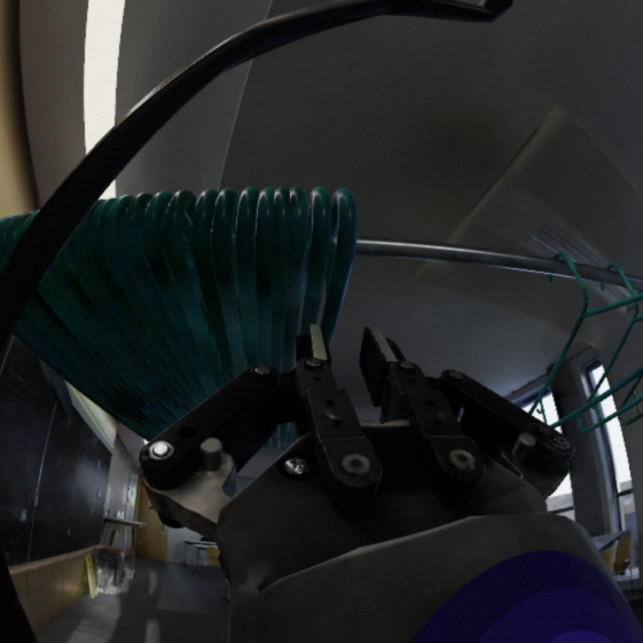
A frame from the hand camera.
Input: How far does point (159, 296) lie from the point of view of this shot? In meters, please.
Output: About 0.17 m from the camera.
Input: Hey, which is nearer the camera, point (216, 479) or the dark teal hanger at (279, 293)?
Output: That's point (216, 479).
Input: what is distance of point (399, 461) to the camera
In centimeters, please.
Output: 8 cm, roughly.
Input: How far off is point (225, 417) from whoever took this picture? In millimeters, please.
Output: 91 mm from the camera.
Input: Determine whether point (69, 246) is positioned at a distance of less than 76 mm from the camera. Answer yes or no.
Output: No.
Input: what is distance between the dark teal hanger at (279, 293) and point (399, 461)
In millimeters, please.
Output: ~108 mm
